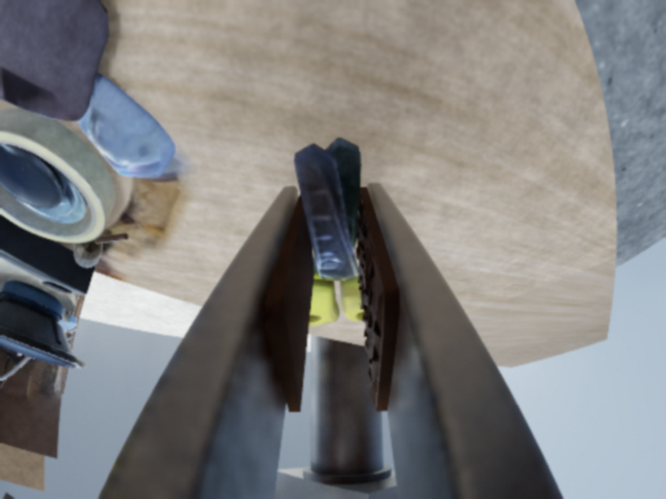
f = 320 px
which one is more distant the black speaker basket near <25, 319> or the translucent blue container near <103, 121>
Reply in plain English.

Seen from the camera, of the black speaker basket near <25, 319> and the translucent blue container near <103, 121> the further one is the black speaker basket.

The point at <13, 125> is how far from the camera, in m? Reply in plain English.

Seen from the camera, the point at <13, 125> lies at a depth of 0.081 meters.

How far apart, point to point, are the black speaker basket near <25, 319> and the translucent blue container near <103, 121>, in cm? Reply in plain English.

distance from the black speaker basket near <25, 319> to the translucent blue container near <103, 121> is roughly 36.6 centimeters

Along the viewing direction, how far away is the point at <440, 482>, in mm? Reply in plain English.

The point at <440, 482> sits 19 millimeters from the camera.

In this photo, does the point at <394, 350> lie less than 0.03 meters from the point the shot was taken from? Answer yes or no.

no

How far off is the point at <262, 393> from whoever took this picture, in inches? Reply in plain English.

Seen from the camera, the point at <262, 393> lies at a depth of 1.5 inches.

